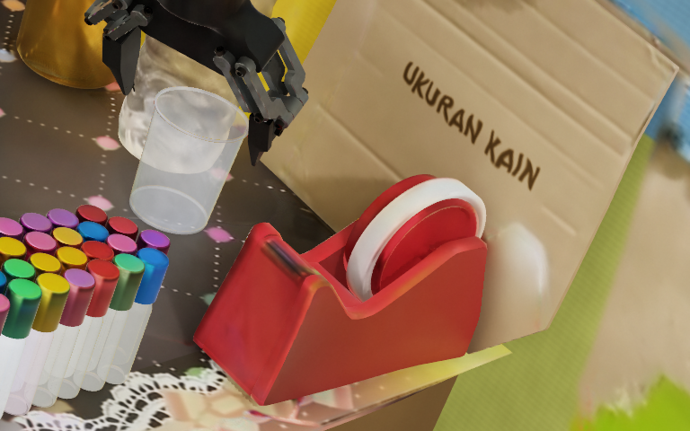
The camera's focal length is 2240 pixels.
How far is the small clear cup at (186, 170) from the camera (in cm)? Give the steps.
Physical size ≈ 8.6 cm
Endpoints: (171, 233), (207, 91)
Size in the image = √((207 - 171)² + (233 - 91)²) = 146 px
Distance = focal length × physical size / size in the image = 2240 × 8.6 / 146 = 131.9 cm
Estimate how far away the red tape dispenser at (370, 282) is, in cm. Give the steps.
Physical size ≈ 16.6 cm
Endpoints: (197, 326), (486, 253)
Size in the image = √((486 - 197)² + (326 - 253)²) = 298 px
Distance = focal length × physical size / size in the image = 2240 × 16.6 / 298 = 124.8 cm
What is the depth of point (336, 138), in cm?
135.5
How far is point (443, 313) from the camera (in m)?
1.24
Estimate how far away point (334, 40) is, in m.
1.36
